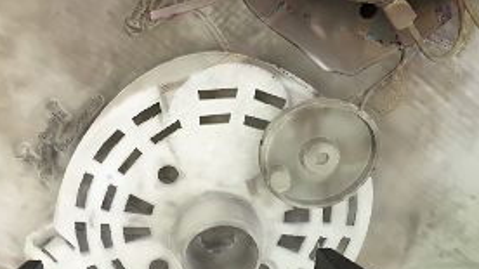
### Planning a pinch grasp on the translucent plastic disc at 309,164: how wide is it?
~45 millimeters

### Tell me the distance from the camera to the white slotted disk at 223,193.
~211 millimeters

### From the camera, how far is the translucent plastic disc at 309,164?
~198 millimeters

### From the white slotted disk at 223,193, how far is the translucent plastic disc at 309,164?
~35 millimeters

